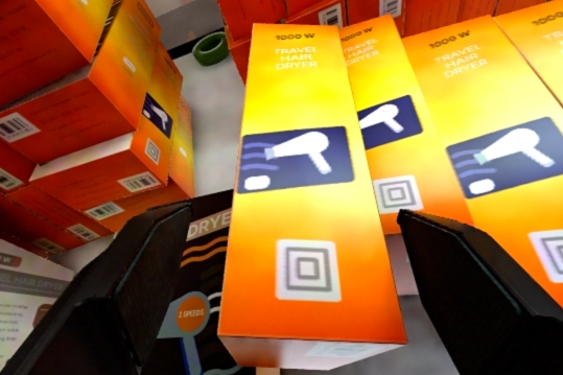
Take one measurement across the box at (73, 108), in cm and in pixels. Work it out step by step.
Real size ≈ 20.3 cm
Opposite edges: (24, 154), (161, 29)
Size in pixels = √((161 − 24)² + (154 − 29)²) = 185 px
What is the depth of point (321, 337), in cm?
8.2
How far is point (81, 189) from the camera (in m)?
0.281
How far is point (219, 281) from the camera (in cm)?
21.2
